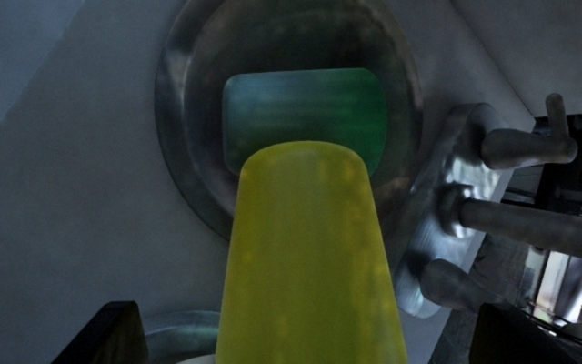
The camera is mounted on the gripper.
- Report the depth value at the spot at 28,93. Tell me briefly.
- It's 4.3 inches away.
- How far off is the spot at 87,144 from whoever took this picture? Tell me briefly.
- Close to 4.7 inches.
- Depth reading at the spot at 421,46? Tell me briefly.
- It's about 7.5 inches away.
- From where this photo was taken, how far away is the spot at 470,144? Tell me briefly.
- Roughly 7.7 inches from the viewpoint.
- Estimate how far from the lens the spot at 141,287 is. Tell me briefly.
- 5.3 inches from the camera.
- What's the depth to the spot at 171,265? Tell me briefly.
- 5.4 inches.
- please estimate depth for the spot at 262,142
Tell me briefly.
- Depth: 5.8 inches.
